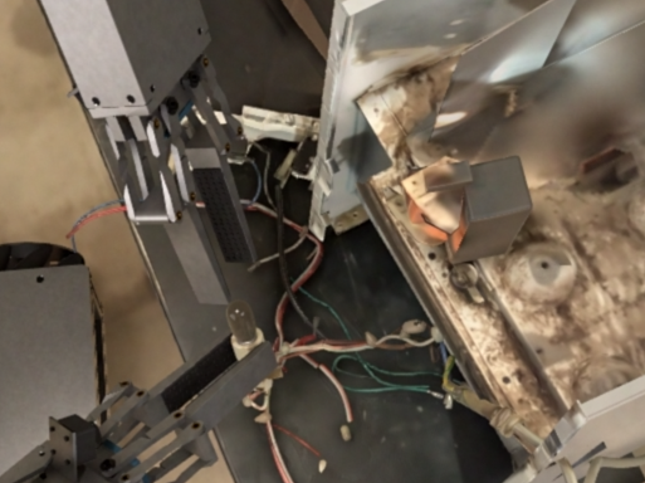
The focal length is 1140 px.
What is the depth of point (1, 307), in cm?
140.5
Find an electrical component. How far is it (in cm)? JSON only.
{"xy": [472, 229], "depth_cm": 61.5}
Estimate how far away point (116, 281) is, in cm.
174.1
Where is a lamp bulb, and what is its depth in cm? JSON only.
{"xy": [248, 326], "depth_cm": 75.0}
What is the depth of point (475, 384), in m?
0.670
